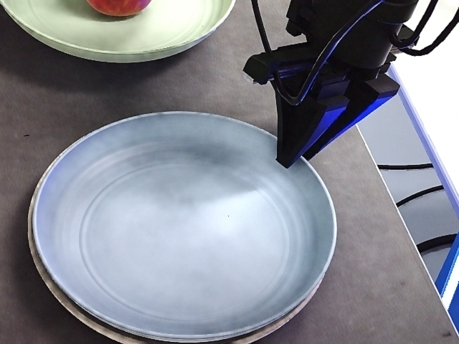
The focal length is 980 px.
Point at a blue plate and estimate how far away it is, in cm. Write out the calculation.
Position in the image: (140, 239)
Edges: (32, 226), (336, 226)
Span in the image = 336 − 32 = 304 px
Real span ≈ 19.6 cm
Depth = focal length × real span / span in the image = 980 × 19.6 / 304 = 63.2 cm
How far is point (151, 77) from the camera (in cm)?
77.2
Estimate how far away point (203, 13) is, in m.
0.797
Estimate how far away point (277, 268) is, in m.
0.634
